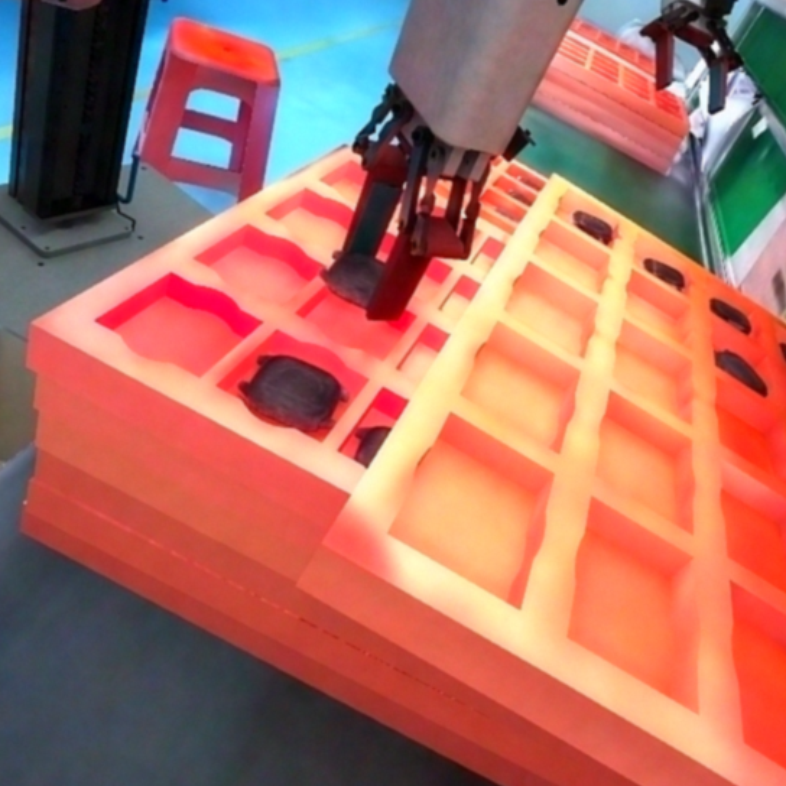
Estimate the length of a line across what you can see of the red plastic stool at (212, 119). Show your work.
True size ≈ 46.3 cm
Edge pixels: (192, 184), (238, 36)
Size in the image = √((238 - 192)² + (184 - 36)²) = 155 px
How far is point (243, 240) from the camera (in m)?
0.449
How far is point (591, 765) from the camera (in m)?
0.383
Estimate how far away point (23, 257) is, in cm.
109.1
